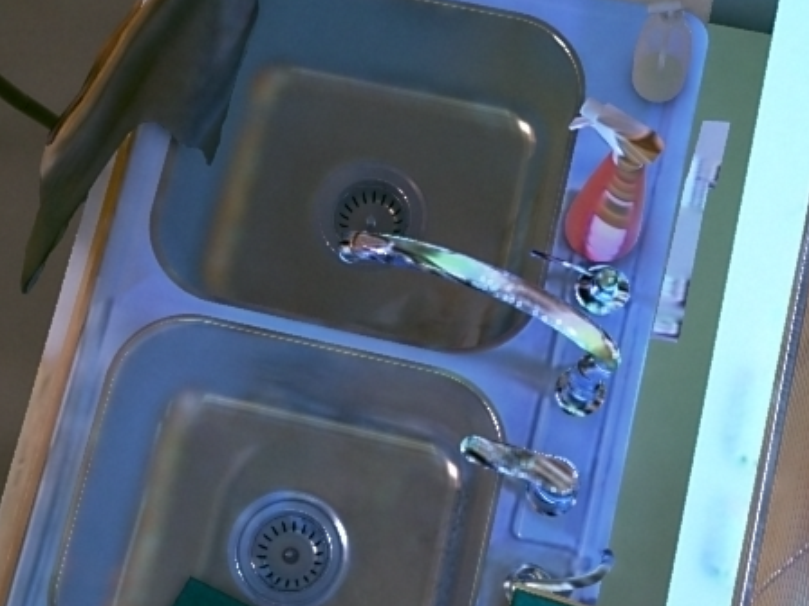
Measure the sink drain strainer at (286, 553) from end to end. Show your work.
Actual span: about 8.3 cm
Opposite edges: (251, 553), (328, 553)
Span in pixels = 328 - 251 = 77 px
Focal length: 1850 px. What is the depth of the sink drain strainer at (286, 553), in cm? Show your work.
Depth = focal length * actual span / span in pixels = 1850 * 8.3 / 77 = 199.4 cm
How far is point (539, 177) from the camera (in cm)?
203.7
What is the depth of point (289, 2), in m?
1.99
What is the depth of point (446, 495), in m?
1.97
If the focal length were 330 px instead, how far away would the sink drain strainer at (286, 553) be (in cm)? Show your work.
Depth = focal length * actual span / span in pixels = 330 * 8.3 / 77 = 35.6 cm
